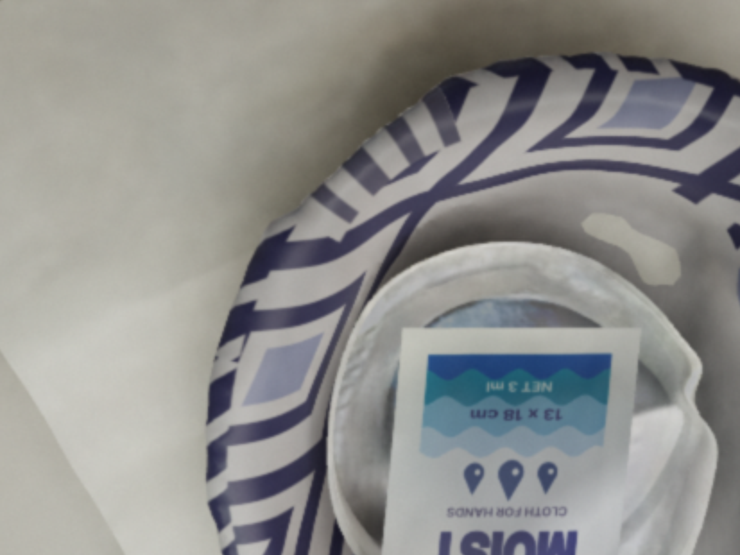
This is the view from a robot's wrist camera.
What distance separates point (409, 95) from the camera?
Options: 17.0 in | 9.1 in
9.1 in
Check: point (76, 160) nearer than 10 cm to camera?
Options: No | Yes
No
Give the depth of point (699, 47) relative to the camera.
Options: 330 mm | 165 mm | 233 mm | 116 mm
233 mm
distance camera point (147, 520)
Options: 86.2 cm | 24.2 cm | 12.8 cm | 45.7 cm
24.2 cm
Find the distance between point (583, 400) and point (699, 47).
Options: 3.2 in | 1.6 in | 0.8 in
3.2 in
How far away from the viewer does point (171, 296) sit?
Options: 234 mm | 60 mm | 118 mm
234 mm
